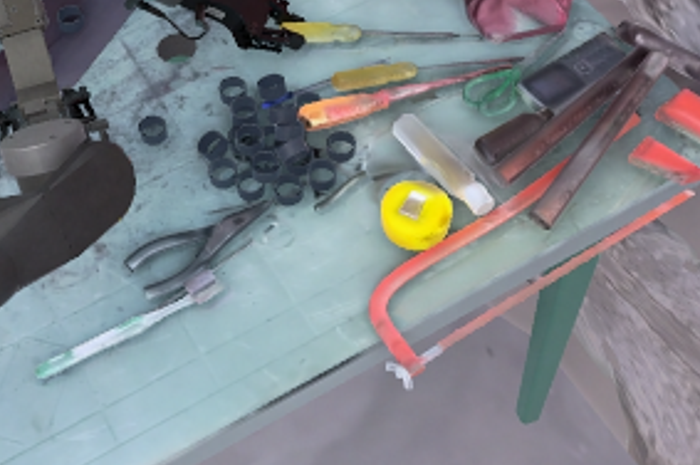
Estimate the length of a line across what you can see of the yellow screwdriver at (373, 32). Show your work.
Real size ≈ 16.8 cm
Edge pixels: (299, 32), (452, 32)
Size in pixels = 452 - 299 = 153 px
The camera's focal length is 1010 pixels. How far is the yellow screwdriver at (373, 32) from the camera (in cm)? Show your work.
Depth = focal length * real size / size in pixels = 1010 * 16.8 / 153 = 110.9 cm
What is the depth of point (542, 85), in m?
1.043
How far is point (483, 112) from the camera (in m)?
1.039
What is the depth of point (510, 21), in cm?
108.4
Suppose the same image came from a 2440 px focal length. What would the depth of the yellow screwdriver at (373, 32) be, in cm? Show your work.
Depth = focal length * real size / size in pixels = 2440 * 16.8 / 153 = 267.9 cm
